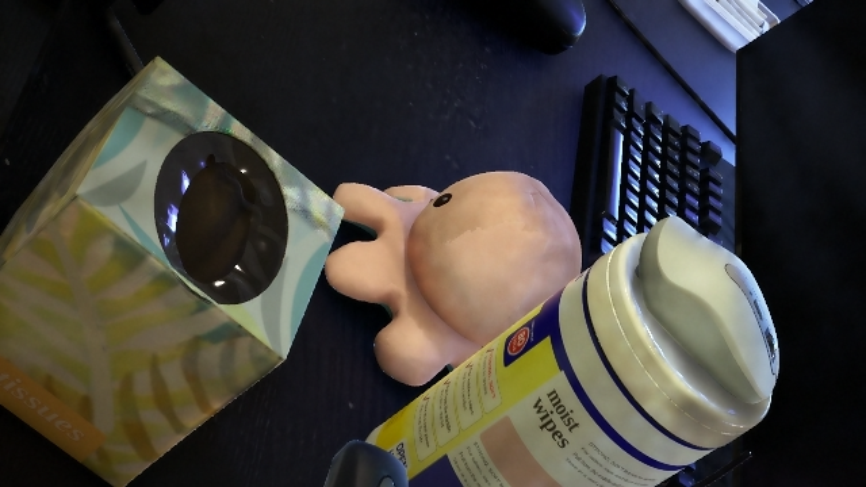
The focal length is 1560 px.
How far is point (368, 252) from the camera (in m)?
0.931
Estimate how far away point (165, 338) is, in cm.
67.1
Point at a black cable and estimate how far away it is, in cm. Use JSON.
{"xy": [696, 98], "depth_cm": 144.8}
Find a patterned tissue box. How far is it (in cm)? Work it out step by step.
Position in the image: (198, 236)
Edges: (33, 428), (266, 143)
Apparent size = sqrt((266 - 33)^2 + (428 - 143)^2) = 368 px
Real size: about 17.0 cm
Distance from the camera = focal length * real size / apparent size = 1560 * 17.0 / 368 = 72.1 cm
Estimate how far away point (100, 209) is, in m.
0.638
